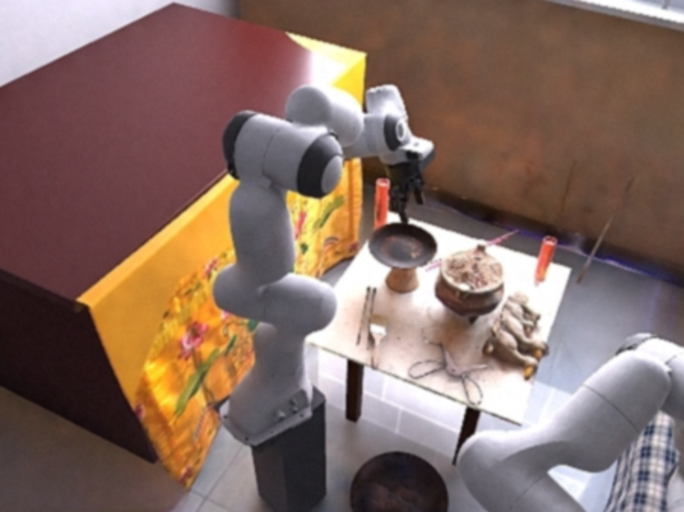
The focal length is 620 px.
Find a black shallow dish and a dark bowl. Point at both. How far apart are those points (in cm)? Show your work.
Black shallow dish: at (389, 244), depth ~ 172.1 cm
Dark bowl: at (419, 494), depth ~ 184.6 cm
Gap across the image ~ 74.8 cm
Depth gap = 184.6 - 172.1 = 12.5 cm
Total distance = sqrt(gap across the image**2 + depth gap**2) = sqrt(74.8**2 + 12.5**2) = 75.8 cm
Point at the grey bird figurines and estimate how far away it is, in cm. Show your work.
Location: (522, 340)
Edges: (494, 323), (545, 342)
Span in pixels = sqrt((545 - 494)**2 + (342 - 323)**2) = 54 px
True span ~ 14.2 cm
Depth = focal length * true span / span in pixels = 620 * 14.2 / 54 = 163.0 cm
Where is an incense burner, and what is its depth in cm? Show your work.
Location: (476, 285)
Edges: (440, 302), (501, 263)
Span in pixels = sqrt((501 - 440)**2 + (302 - 263)**2) = 72 px
True span ~ 19.4 cm
Depth = focal length * true span / span in pixels = 620 * 19.4 / 72 = 167.1 cm
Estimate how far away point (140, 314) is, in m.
1.36
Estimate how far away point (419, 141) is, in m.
1.49
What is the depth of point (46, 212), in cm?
137.8
